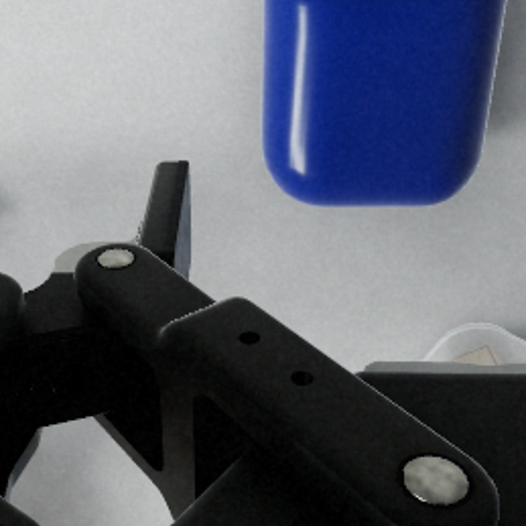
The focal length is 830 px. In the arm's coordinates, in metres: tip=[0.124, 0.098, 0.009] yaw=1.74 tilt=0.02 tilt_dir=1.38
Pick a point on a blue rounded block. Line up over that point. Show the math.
Blue rounded block: pixel (429, 3)
Where the gripper would land: (349, 71)
Gap right in the image ≈ 0.020 m
Gap up in the image ≈ 0.019 m
Image right, in the arm's axes = (cos(yaw), sin(yaw)) = (cos(1.74), sin(1.74)) = (-0.168, 0.986)
Image up, in the arm's axes = (-sin(yaw), cos(yaw)) = (-0.986, -0.168)
Move = gap right × image right + gap up × image up = 0.020 × (-0.168, 0.986) + 0.019 × (-0.986, -0.168) = (-0.022, 0.017) m
Target = tip + move = (0.124, 0.098) + (-0.022, 0.017) = (0.102, 0.115) m
Distance to move = √((-0.022)² + 0.017²) = 0.028 m
Lined up already (within 0.02 m)? 0.028 ≥ 0.02, so no
